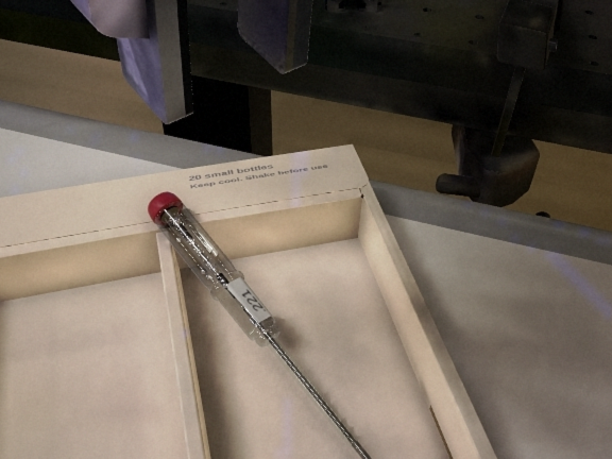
Operator: Straight-line distance, point [125, 6] to the screwdriver @ [208, 264] in centimeters?
Robot: approx. 14.8 centimetres
Operator: I'm trying to figure out if point [45, 447] or point [565, 189] is closer to the camera. Which?
Robot: point [45, 447]
Operator: What's the depth of the screwdriver @ [208, 264] in this frame in centimeters?
Robot: approx. 27.7 centimetres
Operator: i need the depth for point [125, 6]
Measure in centimeters.
Robot: approx. 14.1 centimetres
